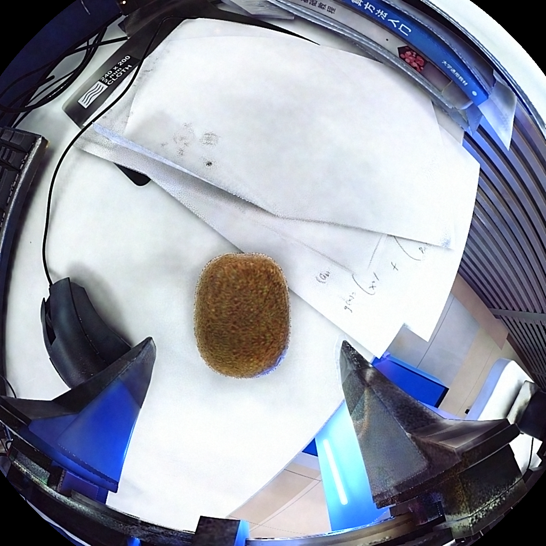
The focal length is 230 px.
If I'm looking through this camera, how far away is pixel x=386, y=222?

15.5 cm

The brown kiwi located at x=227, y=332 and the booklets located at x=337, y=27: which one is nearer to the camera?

the brown kiwi

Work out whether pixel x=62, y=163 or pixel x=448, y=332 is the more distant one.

pixel x=448, y=332

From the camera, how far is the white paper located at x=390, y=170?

15.8 cm

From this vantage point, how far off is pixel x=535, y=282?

50.1 cm

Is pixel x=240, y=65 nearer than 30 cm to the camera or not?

yep

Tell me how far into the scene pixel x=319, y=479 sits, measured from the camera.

87.5 cm

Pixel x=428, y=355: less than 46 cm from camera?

nope

